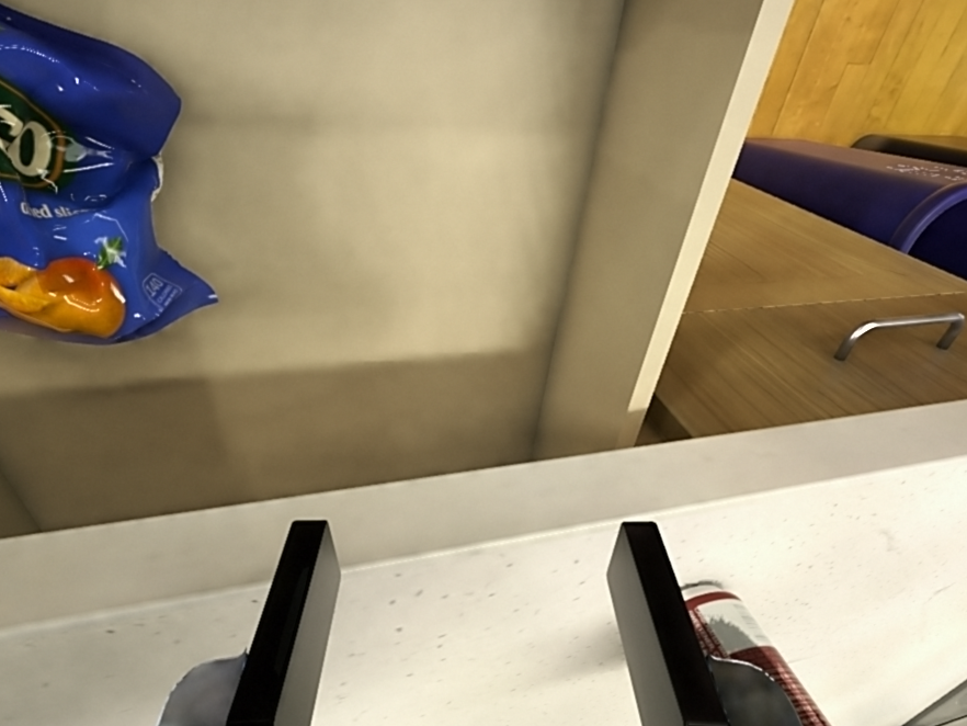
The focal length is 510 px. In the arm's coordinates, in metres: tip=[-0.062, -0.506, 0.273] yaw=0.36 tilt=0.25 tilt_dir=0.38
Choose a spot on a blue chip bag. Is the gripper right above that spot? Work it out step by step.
Blue chip bag: at (67, 242)
Spot straight below the gripper: (375, 214)
Error right in the picture: about -0.115 m
Error up in the picture: about 0.024 m (measured in the arm's xy plane; from this camera angle, the point appears below the landing spot)
Picture right, in the arm's axes = (cos(yaw), sin(yaw)) = (cos(0.36), sin(0.36)) = (0.936, 0.352)
Picture up, in the arm's axes = (-sin(yaw), cos(yaw)) = (-0.352, 0.936)
Move = error right * picture right + error up * picture up = -0.115 * (0.936, 0.352) + 0.024 * (-0.352, 0.936) = (-0.116, -0.018) m
Target = tip + move = (-0.062, -0.506) + (-0.116, -0.018) = (-0.178, -0.524) m
Length of the move = sqrt((-0.116)^2 + (-0.018)^2) = 0.117 m
Lined up (within 0.02 m)? 0.117 >= 0.02, so no
